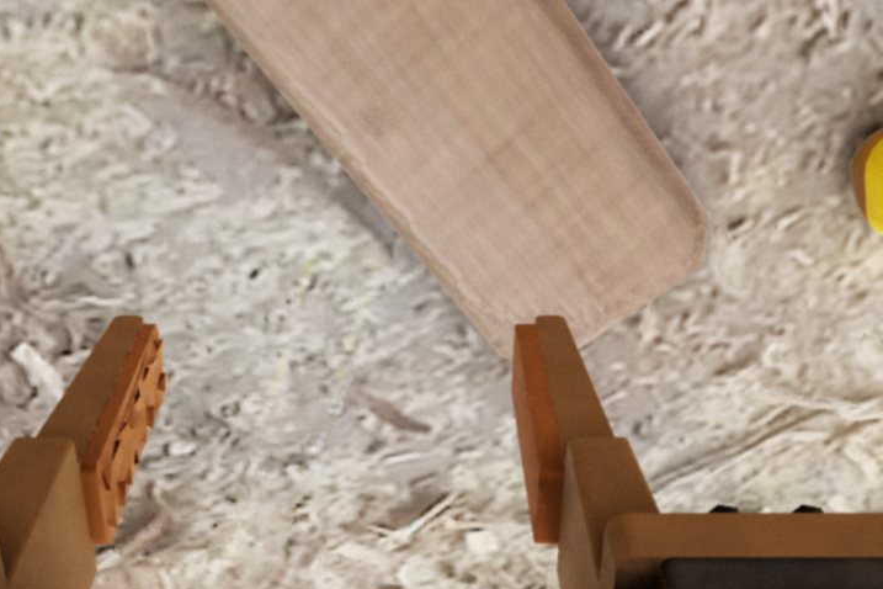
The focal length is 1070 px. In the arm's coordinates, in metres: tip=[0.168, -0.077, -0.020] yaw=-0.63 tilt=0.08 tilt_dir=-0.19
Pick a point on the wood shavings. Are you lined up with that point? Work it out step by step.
Wood shavings: pixel (371, 557)
Spot straight below the gripper: (336, 216)
Gap right in the picture ~ 0.005 m
Gap up in the picture ~ -0.084 m
Picture right, in the arm's axes = (cos(yaw), sin(yaw)) = (cos(-0.63), sin(-0.63)) = (0.808, -0.589)
Picture up, in the arm's axes = (-sin(yaw), cos(yaw)) = (0.589, 0.808)
Move = gap right * picture right + gap up * picture up = 0.005 * (0.808, -0.589) + (-0.084) * (0.589, 0.808) = (-0.045, -0.071) m
Target = tip + move = (0.168, -0.077) + (-0.045, -0.071) = (0.123, -0.148) m
Distance to move = sqrt((-0.045)**2 + (-0.071)**2) = 0.084 m
Lined up (within 0.02 m)? 0.084 >= 0.02, so no
